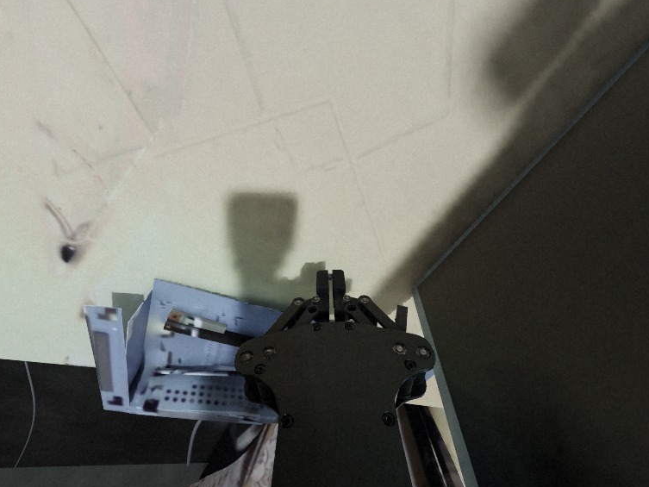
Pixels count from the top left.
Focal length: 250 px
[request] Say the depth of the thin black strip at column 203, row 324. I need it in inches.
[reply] roughly 8.7 inches
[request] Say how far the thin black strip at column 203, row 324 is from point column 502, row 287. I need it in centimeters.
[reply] roughly 22.8 centimeters
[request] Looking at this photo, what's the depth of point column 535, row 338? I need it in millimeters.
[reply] roughly 121 millimeters
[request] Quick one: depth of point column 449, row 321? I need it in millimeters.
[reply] roughly 179 millimeters
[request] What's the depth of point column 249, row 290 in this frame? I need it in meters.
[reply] roughly 0.222 meters
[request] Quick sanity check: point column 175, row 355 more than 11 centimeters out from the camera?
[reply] yes
